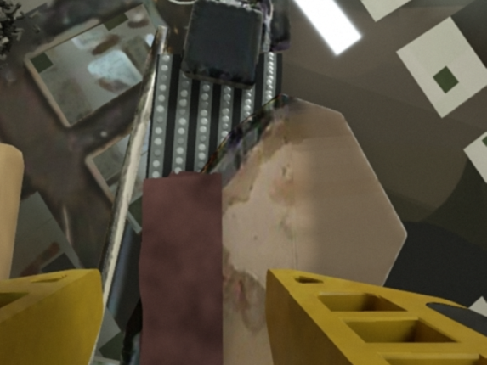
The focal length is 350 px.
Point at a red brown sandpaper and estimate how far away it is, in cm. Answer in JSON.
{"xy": [166, 353], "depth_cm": 12.2}
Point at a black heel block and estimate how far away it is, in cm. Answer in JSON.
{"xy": [218, 37], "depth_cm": 13.2}
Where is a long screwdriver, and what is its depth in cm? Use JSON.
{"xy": [139, 125], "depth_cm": 14.0}
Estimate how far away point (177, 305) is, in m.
0.126
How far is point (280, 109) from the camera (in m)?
0.146
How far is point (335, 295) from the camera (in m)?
0.062
